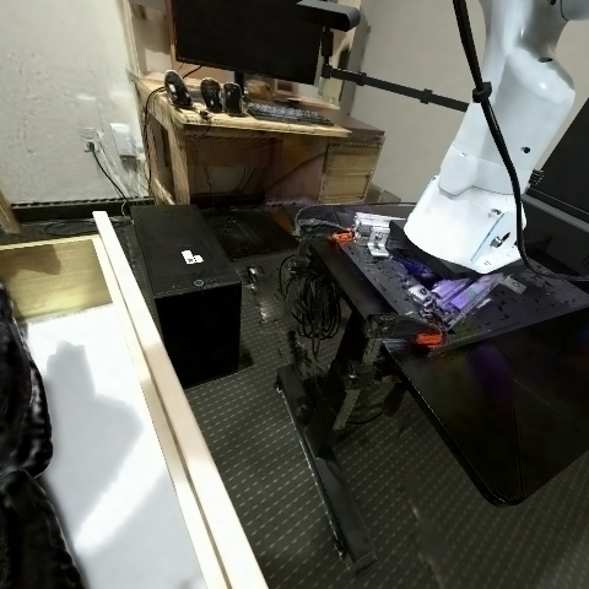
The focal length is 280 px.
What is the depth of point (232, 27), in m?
1.152
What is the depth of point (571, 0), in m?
0.282
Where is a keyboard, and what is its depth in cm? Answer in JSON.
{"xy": [309, 119], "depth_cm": 134.3}
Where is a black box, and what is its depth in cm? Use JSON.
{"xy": [180, 290], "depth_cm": 76.7}
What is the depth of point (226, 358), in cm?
103.7
